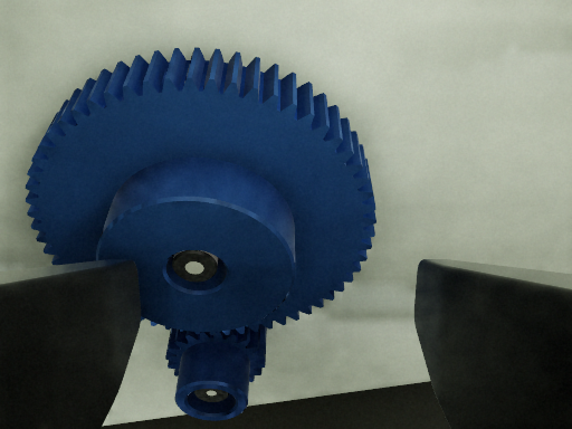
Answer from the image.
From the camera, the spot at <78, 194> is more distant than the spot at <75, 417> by 4 cm.
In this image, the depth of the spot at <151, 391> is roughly 16 cm.
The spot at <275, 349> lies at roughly 15 cm from the camera.
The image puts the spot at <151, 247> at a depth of 10 cm.
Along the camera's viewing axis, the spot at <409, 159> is 11 cm out.
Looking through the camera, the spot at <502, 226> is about 12 cm away.
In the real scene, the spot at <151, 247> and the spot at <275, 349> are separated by 6 cm, point to point.
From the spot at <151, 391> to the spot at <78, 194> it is 8 cm.
